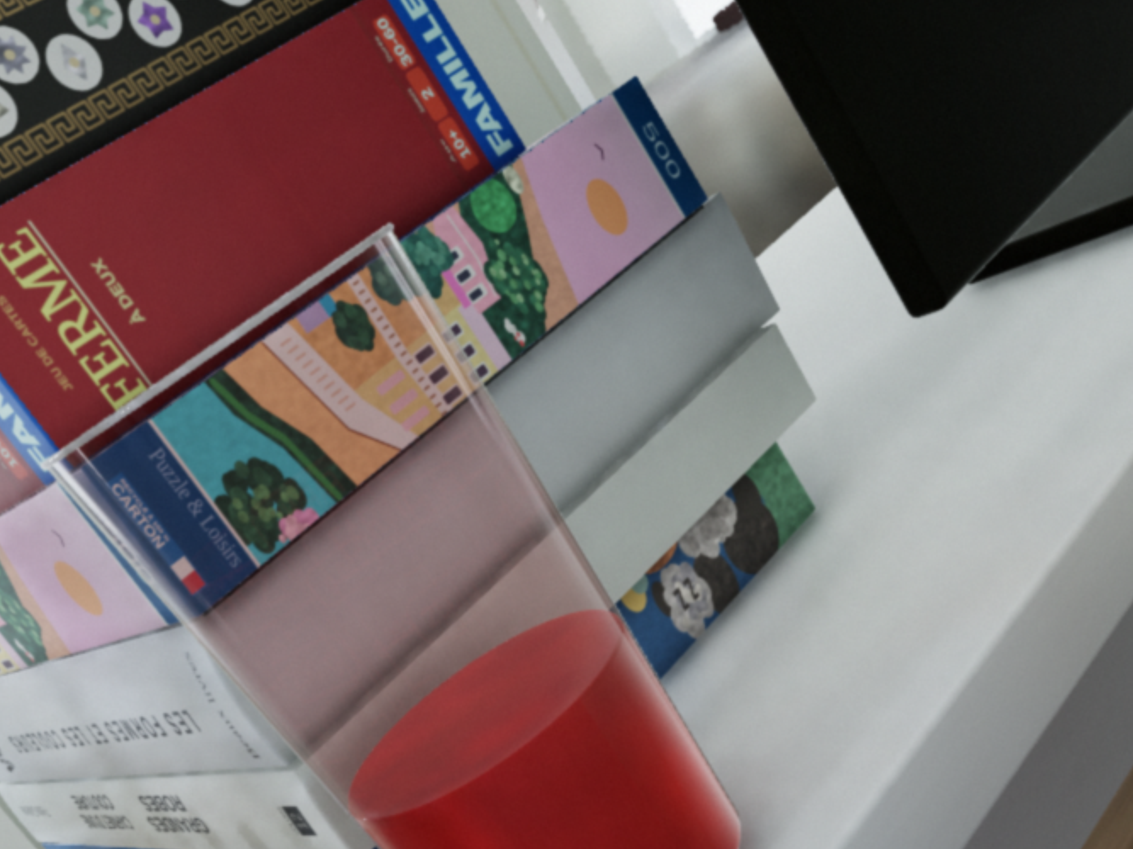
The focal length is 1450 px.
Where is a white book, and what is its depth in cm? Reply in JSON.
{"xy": [574, 420], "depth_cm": 45.9}
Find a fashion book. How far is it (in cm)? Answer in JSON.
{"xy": [653, 500], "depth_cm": 46.7}
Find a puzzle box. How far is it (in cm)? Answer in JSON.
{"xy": [486, 272], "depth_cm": 44.1}
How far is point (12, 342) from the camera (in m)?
0.370
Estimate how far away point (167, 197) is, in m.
0.398
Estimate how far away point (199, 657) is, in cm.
38.7
